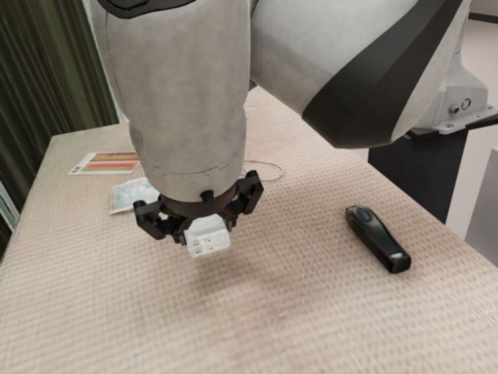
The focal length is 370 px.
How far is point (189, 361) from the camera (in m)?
0.376
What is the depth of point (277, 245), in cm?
50.7
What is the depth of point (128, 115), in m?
0.221
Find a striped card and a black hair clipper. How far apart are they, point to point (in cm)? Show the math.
Striped card: pixel (98, 166), depth: about 75.5 cm
Black hair clipper: pixel (391, 247), depth: about 45.0 cm
Difference in the image plane: about 50.0 cm
Depth difference = 75.5 - 45.0 = 30.5 cm
Straight-line distance = sqrt(difference in the image plane^2 + depth difference^2) = sqrt(50.0^2 + 30.5^2) = 58.6 cm
